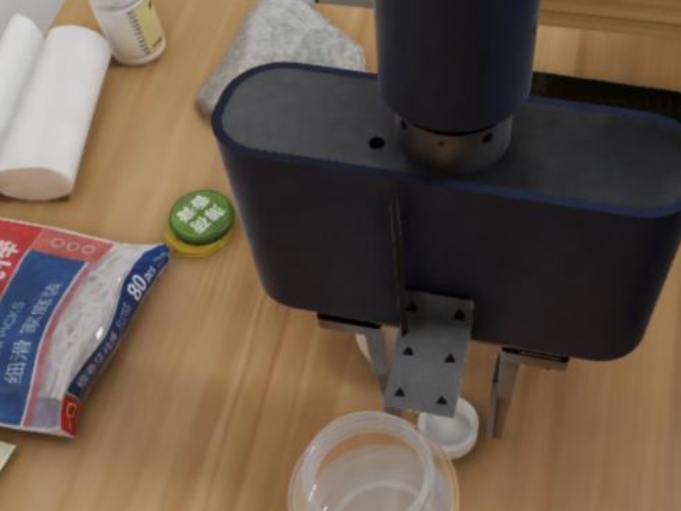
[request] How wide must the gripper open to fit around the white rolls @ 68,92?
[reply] 4.5 cm or so.
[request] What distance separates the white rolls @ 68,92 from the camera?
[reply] Depth: 53.6 cm.
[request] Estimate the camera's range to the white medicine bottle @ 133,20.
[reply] Roughly 55.9 cm.
